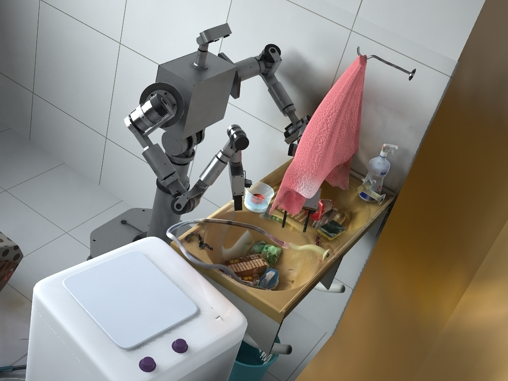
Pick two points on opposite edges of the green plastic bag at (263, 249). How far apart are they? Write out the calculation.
Actual span ~ 11.0 cm
Endpoints: (254, 244), (277, 259)
Apparent span = sqrt((277 - 254)**2 + (259 - 244)**2) = 27 px
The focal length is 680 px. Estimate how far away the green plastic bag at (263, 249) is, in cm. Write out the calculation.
Depth = focal length * actual span / apparent span = 680 * 11.0 / 27 = 277.0 cm
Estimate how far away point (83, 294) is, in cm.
203.6
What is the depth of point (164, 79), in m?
2.537
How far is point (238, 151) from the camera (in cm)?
233.4
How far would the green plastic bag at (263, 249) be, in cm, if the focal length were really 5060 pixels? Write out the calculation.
Depth = focal length * actual span / apparent span = 5060 * 11.0 / 27 = 2061.5 cm
